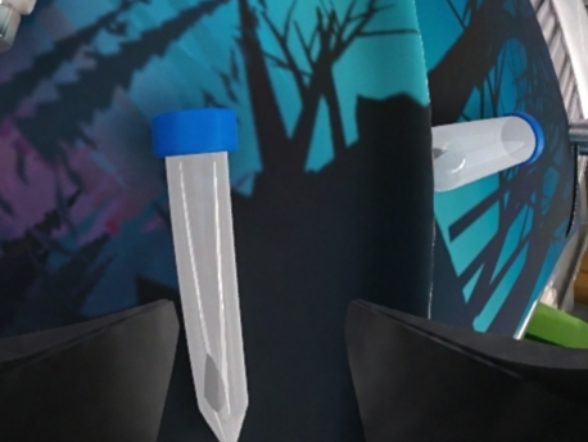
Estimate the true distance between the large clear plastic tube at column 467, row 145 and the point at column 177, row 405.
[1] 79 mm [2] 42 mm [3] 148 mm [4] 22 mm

[3] 148 mm

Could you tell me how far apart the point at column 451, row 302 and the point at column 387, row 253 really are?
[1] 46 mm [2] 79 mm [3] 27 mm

[2] 79 mm

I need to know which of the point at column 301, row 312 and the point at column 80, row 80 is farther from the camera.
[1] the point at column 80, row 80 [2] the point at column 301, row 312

[2] the point at column 301, row 312

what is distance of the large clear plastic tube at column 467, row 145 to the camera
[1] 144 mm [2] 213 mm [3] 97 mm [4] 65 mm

[1] 144 mm

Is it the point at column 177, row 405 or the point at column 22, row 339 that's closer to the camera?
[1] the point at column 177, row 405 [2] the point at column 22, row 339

[2] the point at column 22, row 339

